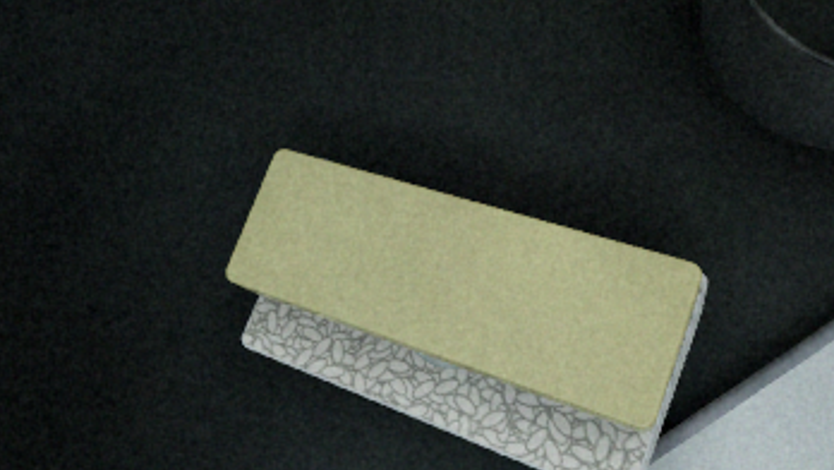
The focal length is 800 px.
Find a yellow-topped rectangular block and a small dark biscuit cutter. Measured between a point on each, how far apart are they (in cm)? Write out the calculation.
Yellow-topped rectangular block: pixel (341, 262), depth: about 12.7 cm
Small dark biscuit cutter: pixel (736, 39), depth: about 13.4 cm
Offset across the image: about 7.6 cm
Depth offset = 13.4 - 12.7 = 0.7 cm
Total distance = sqrt(offset across the image^2 + depth offset^2) = sqrt(7.6^2 + 0.7^2) = 7.6 cm
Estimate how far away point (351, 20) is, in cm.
17.4
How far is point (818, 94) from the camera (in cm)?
12.7
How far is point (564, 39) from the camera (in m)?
0.162
